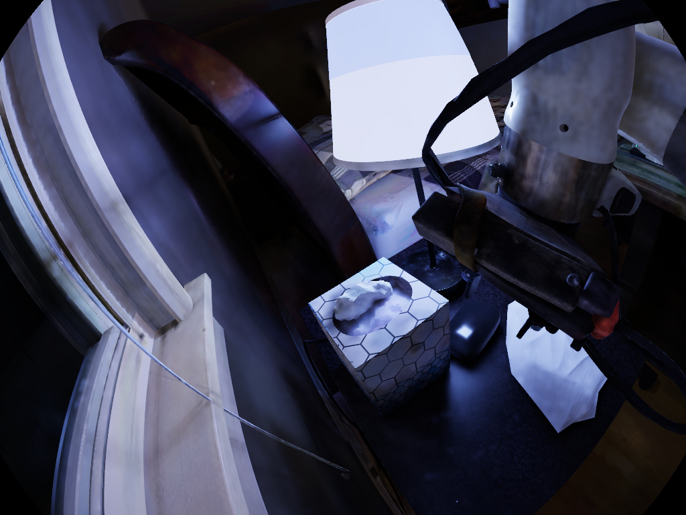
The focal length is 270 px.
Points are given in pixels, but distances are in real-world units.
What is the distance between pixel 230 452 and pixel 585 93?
292 millimetres

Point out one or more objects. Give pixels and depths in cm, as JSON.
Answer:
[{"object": "blind pull cord", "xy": [118, 326], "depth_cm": 10.9}, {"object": "black computer mouse", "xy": [485, 320], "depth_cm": 31.4}, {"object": "patterned tissue box", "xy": [378, 351], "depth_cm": 22.6}]

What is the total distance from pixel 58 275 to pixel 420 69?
1.173ft

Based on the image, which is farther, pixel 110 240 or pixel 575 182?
pixel 110 240

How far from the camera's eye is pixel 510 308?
0.338 meters

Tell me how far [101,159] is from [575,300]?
0.375 metres

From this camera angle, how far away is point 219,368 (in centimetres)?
25.5

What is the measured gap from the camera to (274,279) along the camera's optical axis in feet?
6.165

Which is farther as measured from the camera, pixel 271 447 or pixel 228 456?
pixel 271 447

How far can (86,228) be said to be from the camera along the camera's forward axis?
182 mm

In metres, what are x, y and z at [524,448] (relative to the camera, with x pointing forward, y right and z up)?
(0.194, 0.194, -0.204)

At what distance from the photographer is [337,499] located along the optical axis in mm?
314

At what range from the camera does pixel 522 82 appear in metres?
0.112

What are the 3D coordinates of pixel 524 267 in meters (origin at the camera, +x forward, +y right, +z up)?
(0.122, 0.096, -0.005)

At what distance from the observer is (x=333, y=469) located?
0.425 m

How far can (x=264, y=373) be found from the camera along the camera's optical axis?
45.9cm

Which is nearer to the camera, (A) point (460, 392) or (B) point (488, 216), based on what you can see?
(B) point (488, 216)

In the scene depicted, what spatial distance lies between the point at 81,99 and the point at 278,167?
0.369 m
